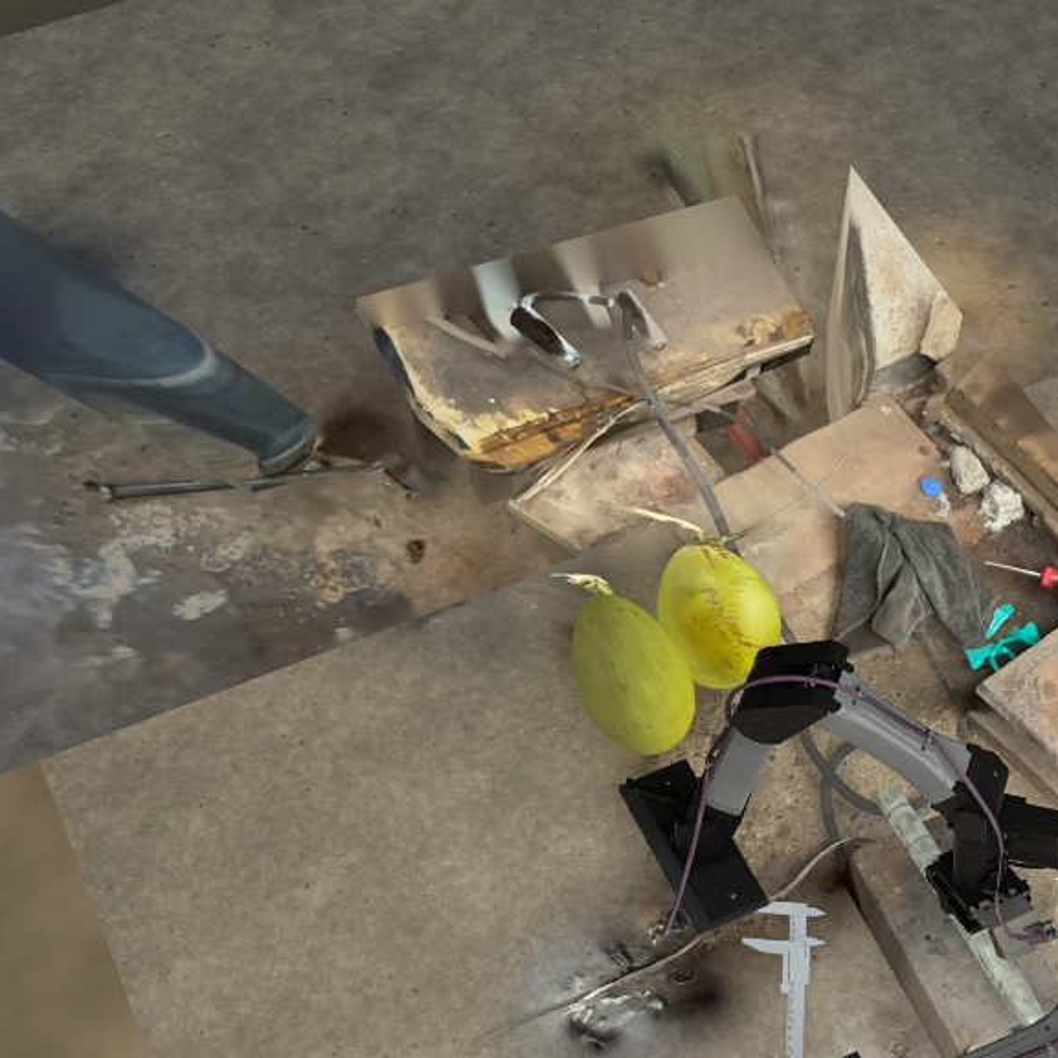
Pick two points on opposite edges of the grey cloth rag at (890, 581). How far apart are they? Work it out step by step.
Physical span ≈ 19.4 cm
Edge pixels: (839, 584), (978, 578)
Span in the image = √((978 − 839)² + (584 − 578)²) = 139 px
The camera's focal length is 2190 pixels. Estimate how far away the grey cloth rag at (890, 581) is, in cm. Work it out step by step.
Distance from the camera = focal length × physical span / span in the image = 2190 × 19.4 / 139 = 305.7 cm
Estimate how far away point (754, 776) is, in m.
2.535
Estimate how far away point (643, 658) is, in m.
2.816
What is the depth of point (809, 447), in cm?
320.5
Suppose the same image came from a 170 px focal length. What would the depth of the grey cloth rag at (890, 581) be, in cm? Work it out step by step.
Distance from the camera = focal length × physical span / span in the image = 170 × 19.4 / 139 = 23.7 cm
